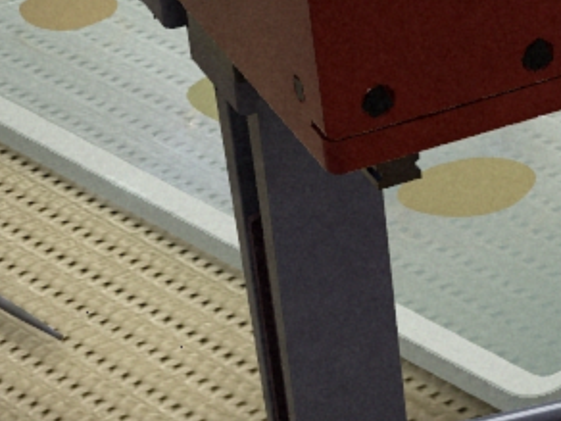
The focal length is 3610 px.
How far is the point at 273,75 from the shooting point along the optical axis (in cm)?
54.3

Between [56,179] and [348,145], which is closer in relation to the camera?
[348,145]

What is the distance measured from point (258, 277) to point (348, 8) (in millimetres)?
125

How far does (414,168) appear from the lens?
53.5 centimetres

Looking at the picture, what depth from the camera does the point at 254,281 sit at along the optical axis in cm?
63.7

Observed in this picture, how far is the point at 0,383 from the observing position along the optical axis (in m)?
0.705

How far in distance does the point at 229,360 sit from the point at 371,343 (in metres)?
0.082

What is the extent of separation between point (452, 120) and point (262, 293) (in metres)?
0.112

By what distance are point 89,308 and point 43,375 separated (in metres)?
0.027

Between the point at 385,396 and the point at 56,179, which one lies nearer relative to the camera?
the point at 385,396

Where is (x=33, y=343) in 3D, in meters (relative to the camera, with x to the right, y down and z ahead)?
(-0.049, 0.026, 0.718)

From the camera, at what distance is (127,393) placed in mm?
700

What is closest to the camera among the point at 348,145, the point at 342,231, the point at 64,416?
the point at 348,145

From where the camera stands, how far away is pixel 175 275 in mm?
741

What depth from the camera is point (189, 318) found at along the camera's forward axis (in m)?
0.725

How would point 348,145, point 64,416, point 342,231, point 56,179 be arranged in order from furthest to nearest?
point 56,179
point 64,416
point 342,231
point 348,145

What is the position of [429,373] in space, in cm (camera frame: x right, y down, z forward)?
(2.9, 3.2, 70.4)

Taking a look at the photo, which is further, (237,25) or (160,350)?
(160,350)

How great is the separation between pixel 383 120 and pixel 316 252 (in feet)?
0.308

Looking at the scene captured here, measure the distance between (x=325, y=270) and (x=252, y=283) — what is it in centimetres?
2.0

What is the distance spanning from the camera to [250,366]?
0.708 metres

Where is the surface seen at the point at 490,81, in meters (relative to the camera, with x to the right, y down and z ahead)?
(0.031, -0.019, 0.531)

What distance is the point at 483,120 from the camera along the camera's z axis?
534mm
